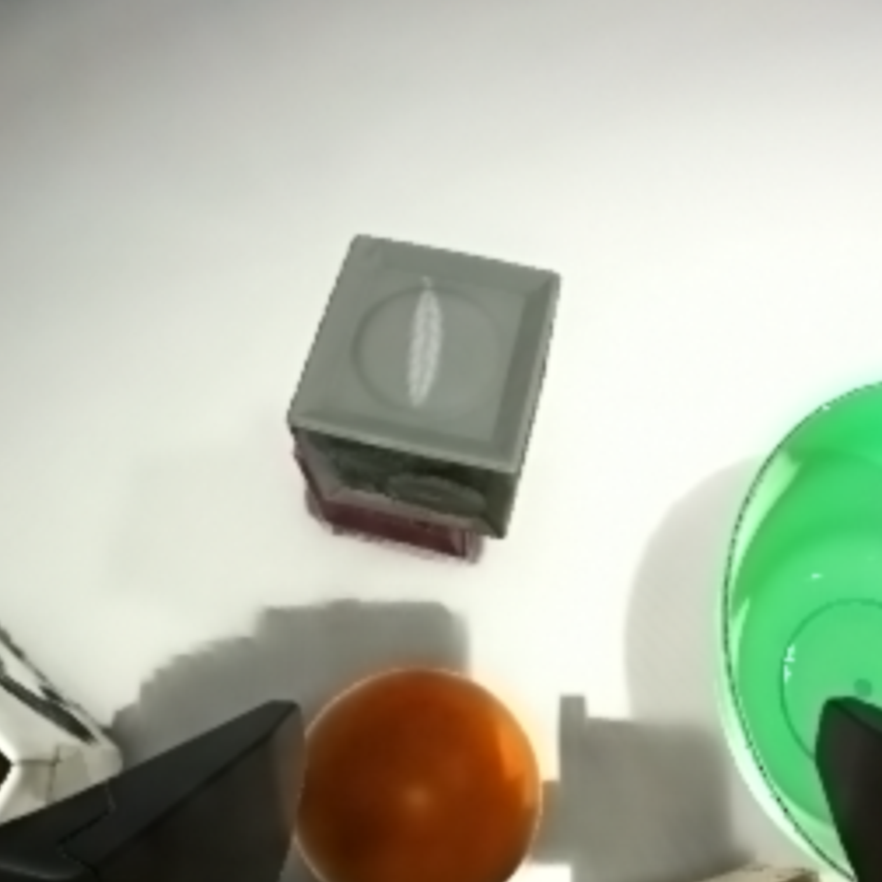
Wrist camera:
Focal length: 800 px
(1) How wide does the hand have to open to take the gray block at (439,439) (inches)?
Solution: 2.2
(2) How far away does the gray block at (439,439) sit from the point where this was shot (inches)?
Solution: 7.0
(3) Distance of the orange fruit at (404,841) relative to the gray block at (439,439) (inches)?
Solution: 3.7
